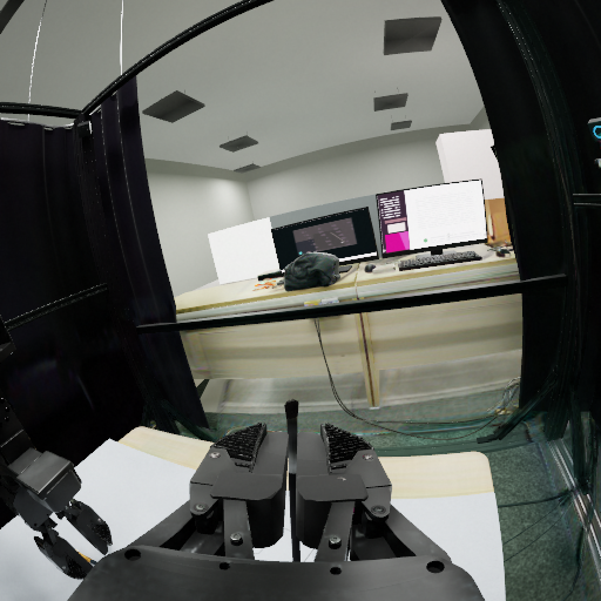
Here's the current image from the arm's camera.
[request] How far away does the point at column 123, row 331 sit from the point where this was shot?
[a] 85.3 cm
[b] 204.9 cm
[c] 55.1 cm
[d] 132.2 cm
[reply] d
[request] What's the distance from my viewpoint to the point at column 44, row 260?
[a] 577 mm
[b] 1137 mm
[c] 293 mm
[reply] b
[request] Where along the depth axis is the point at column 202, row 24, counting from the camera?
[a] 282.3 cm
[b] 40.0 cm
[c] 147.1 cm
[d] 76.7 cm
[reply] d
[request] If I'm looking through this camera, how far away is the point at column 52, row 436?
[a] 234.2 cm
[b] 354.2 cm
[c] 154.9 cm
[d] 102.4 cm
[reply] d
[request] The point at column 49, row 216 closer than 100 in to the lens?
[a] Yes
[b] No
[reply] a
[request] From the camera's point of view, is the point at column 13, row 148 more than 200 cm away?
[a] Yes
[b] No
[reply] b
